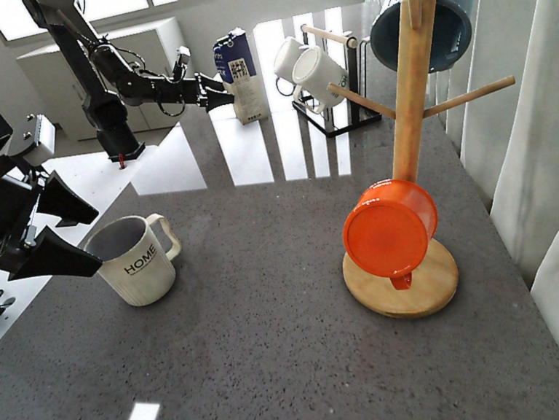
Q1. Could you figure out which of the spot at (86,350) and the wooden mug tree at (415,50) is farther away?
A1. spot at (86,350)

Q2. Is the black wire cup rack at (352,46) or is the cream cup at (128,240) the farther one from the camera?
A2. black wire cup rack

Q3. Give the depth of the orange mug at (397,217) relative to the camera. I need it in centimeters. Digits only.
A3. 23.6

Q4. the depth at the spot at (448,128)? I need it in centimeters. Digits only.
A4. 58.6

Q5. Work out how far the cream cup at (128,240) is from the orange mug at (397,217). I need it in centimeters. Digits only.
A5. 36.8

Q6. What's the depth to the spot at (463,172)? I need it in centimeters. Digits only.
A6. 50.4

